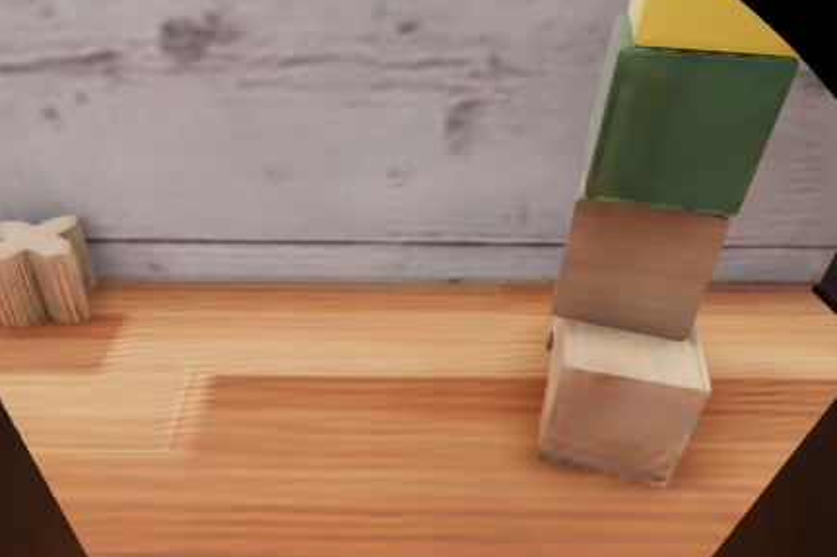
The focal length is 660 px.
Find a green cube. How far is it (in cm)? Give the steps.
Position in the image: (678, 152)
Edge pixels: (594, 103), (766, 147)
Span in pixels = sqrt((766 - 594)^2 + (147 - 103)^2) = 178 px
Physical span: about 3.3 cm
Depth = focal length * physical span / span in pixels = 660 * 3.3 / 178 = 12.2 cm
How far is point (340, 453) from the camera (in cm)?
15.8
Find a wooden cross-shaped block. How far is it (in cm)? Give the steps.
Position in the image: (37, 278)
Edge pixels: (31, 225), (43, 320)
Span in pixels = sqrt((43 - 31)^2 + (320 - 225)^2) = 96 px
Physical span: about 2.8 cm
Depth = focal length * physical span / span in pixels = 660 * 2.8 / 96 = 19.2 cm
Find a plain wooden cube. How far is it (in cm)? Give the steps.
Position in the image: (655, 274)
Edge pixels: (565, 242), (706, 286)
Span in pixels = sqrt((706 - 565)^2 + (286 - 242)^2) = 148 px
Physical span: about 2.9 cm
Depth = focal length * physical span / span in pixels = 660 * 2.9 / 148 = 12.9 cm
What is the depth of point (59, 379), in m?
0.18
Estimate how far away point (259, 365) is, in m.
0.18
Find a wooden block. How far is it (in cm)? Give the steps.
Position in the image: (632, 429)
Edge pixels: (619, 477), (630, 331)
Span in pixels = sqrt((630 - 619)^2 + (477 - 331)^2) = 146 px
Physical span: about 3.4 cm
Depth = focal length * physical span / span in pixels = 660 * 3.4 / 146 = 15.4 cm
